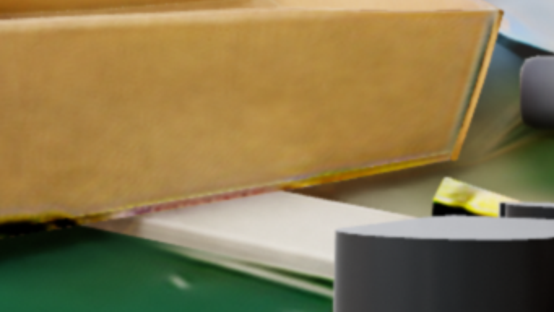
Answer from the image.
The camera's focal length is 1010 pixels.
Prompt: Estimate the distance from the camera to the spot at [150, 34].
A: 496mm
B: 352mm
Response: B

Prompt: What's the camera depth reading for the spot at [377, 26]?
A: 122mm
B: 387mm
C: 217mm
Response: B

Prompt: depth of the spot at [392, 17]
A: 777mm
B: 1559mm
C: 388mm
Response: C

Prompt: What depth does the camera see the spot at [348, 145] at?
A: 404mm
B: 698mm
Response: A

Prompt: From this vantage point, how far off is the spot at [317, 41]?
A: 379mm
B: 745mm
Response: A

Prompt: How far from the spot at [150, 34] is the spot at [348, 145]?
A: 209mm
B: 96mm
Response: B

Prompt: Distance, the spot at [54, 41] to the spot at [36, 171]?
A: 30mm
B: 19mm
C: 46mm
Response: C

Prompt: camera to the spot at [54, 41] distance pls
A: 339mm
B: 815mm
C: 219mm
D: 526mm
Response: A

